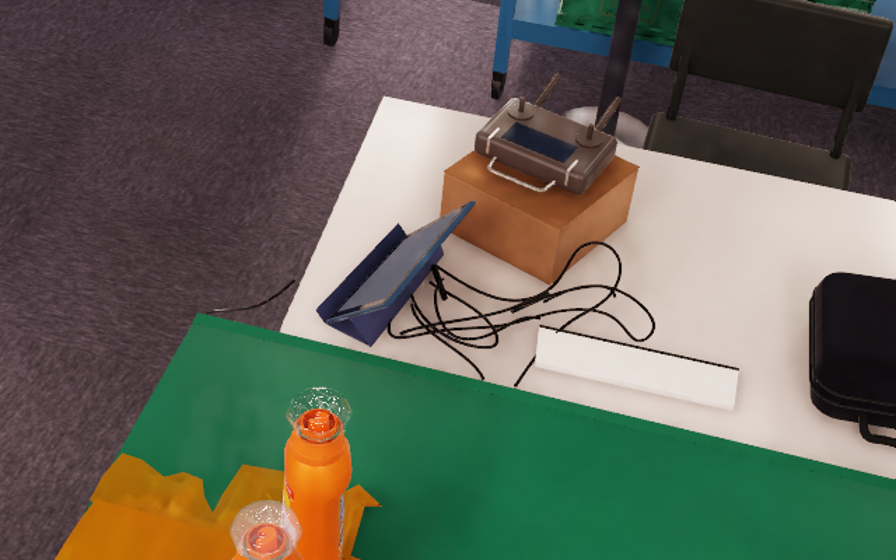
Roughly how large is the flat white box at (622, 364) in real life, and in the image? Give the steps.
True size ≈ 27.9 cm
Edge pixels: (536, 345), (736, 389)
Apparent size = √((736 − 536)² + (389 − 345)²) = 205 px
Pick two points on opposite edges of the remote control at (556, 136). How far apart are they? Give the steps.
True size ≈ 18.8 cm
Edge pixels: (497, 113), (613, 158)
Apparent size = √((613 − 497)² + (158 − 113)²) = 124 px
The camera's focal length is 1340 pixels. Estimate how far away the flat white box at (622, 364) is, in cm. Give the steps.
Distance from the camera = focal length × true size / apparent size = 1340 × 27.9 / 205 = 182.4 cm
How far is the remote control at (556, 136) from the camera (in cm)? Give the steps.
Distance from the camera = focal length × true size / apparent size = 1340 × 18.8 / 124 = 203.2 cm
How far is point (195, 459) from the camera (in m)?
1.660
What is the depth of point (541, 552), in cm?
160.1
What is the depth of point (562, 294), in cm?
194.2
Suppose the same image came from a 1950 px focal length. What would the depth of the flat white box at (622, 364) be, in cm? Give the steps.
Distance from the camera = focal length × true size / apparent size = 1950 × 27.9 / 205 = 265.4 cm
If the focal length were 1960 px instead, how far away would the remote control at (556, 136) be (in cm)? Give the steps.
Distance from the camera = focal length × true size / apparent size = 1960 × 18.8 / 124 = 297.2 cm
